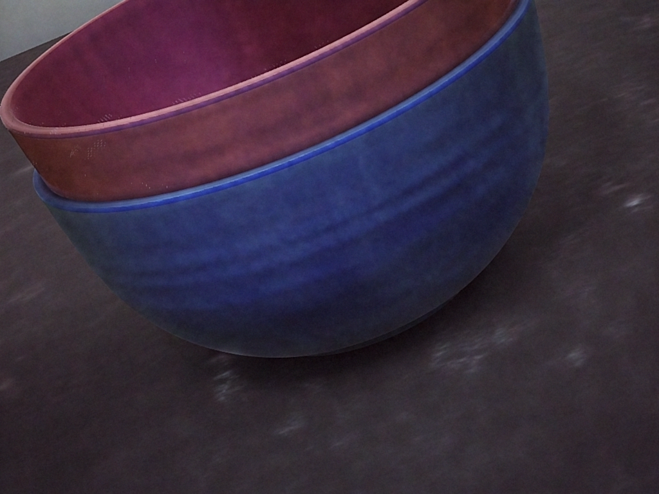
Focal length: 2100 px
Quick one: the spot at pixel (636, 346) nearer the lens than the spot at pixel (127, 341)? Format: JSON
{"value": true}
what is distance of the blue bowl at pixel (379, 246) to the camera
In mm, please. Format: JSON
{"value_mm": 530}
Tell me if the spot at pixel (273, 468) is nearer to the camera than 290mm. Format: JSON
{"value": false}
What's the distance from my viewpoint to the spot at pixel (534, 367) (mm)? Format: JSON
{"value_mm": 529}
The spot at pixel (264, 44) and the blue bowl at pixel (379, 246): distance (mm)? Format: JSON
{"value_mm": 135}
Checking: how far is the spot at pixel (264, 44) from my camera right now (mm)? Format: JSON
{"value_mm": 645}
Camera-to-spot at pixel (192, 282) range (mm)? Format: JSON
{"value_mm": 538}
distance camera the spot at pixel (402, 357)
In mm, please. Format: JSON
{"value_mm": 563}
